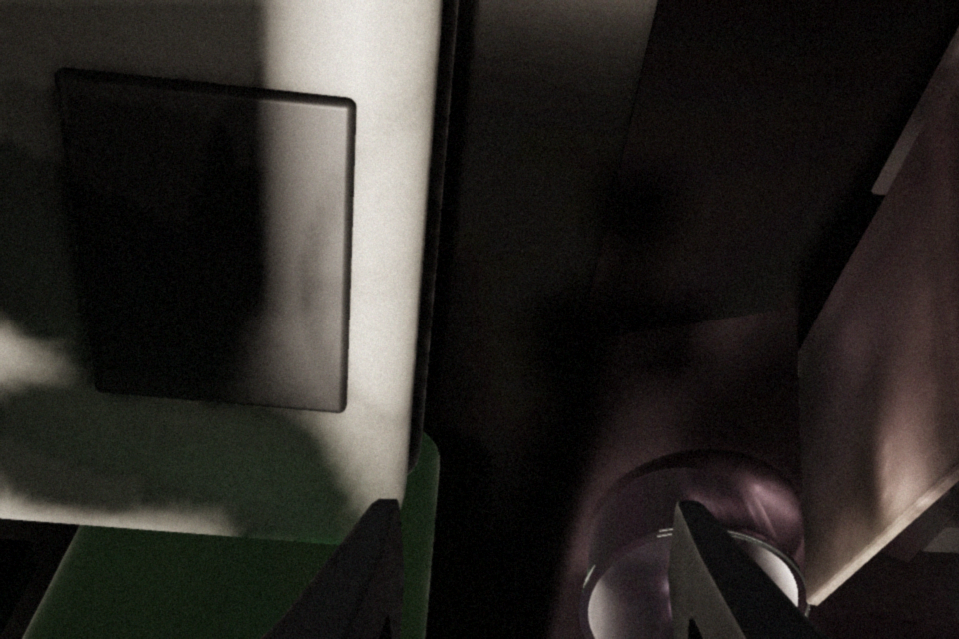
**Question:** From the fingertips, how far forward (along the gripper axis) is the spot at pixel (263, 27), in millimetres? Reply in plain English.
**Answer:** The spot at pixel (263, 27): 392 mm.

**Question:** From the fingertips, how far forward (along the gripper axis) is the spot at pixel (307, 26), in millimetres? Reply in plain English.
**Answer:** The spot at pixel (307, 26): 392 mm.

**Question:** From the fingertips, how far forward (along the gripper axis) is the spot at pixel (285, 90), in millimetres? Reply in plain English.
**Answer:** The spot at pixel (285, 90): 391 mm.

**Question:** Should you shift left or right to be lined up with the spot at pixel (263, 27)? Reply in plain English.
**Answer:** I'd say left.

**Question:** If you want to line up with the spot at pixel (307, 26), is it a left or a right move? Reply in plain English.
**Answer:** left

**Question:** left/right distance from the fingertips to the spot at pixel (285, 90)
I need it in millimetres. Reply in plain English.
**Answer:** Approximately 118 mm to the left.

